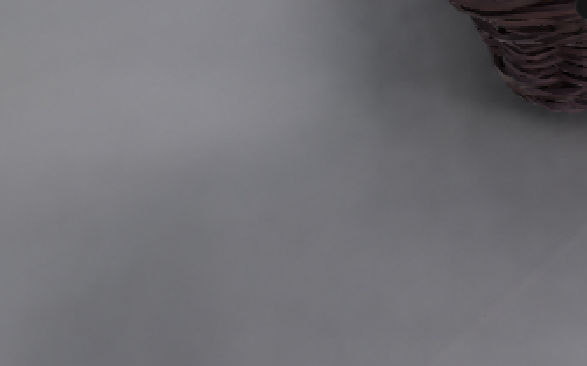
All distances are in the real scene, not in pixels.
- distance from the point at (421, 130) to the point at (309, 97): 5 cm.
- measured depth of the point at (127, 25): 45 cm.
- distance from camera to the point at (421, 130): 38 cm.
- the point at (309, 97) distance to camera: 40 cm.
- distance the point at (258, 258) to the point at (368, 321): 5 cm.
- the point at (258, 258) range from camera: 35 cm.
